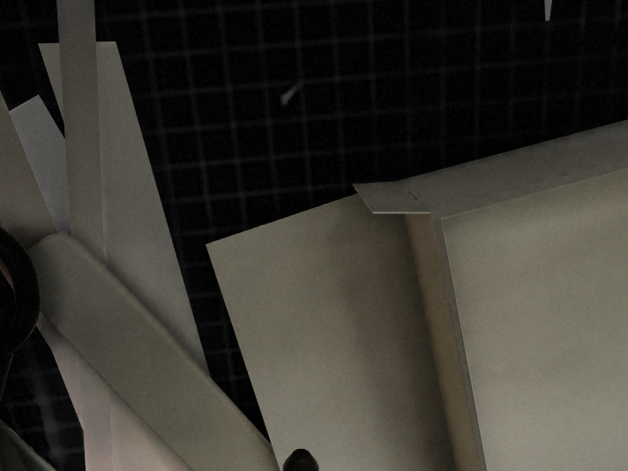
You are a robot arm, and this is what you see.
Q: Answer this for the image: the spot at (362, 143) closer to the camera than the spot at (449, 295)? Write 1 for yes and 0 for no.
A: 0
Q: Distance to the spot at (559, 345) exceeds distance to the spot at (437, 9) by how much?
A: roughly 32 millimeters
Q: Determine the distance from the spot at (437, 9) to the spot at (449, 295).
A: roughly 78 millimeters
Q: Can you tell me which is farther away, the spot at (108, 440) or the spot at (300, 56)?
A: the spot at (108, 440)
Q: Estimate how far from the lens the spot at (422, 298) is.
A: roughly 191 millimeters
